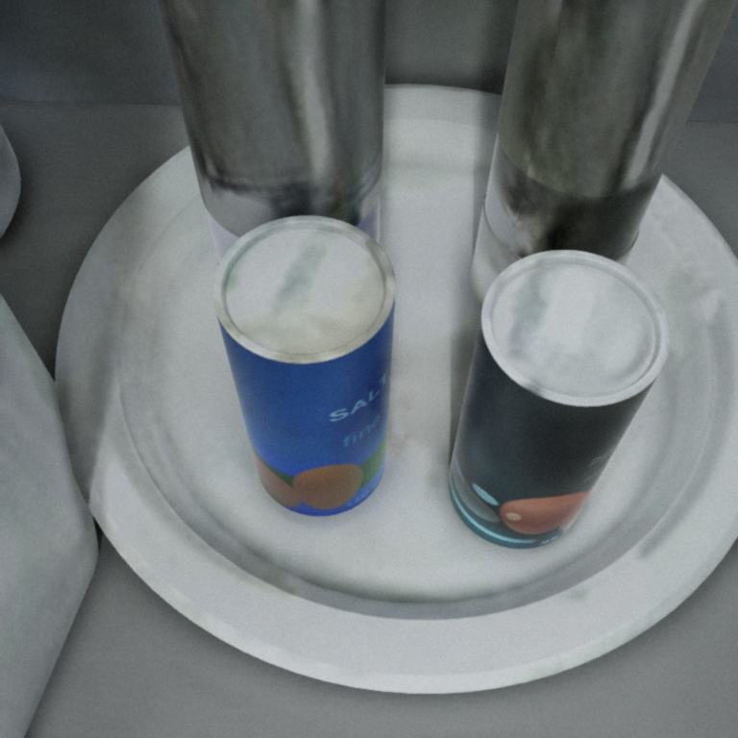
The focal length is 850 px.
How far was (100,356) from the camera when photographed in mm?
269

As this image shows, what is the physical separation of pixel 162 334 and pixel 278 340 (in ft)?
0.38

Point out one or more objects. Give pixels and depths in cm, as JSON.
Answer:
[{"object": "blue shaker", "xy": [276, 306], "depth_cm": 19.0}, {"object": "black shaker", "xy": [580, 324], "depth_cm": 18.8}]

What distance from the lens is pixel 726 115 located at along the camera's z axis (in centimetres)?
34.6

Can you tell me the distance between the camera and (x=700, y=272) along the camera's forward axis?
0.29m

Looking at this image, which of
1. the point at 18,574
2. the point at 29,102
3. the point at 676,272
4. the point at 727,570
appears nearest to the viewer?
the point at 18,574

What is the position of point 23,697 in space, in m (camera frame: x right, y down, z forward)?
(-0.090, 0.085, 0.220)

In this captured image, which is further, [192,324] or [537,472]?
[192,324]

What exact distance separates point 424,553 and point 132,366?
4.38 inches

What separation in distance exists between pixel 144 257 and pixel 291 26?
0.476 ft

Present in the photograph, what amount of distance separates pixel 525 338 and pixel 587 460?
36 millimetres

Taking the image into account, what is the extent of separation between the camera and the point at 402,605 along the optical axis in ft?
0.78

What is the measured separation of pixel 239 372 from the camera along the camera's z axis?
19.7 centimetres

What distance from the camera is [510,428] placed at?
7.61 inches

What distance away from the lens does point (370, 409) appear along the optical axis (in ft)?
0.69

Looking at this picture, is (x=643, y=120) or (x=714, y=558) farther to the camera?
(x=714, y=558)

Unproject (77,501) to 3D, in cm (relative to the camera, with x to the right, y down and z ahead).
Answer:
(-8.3, 3.8, 24.1)

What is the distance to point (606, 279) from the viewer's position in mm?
195
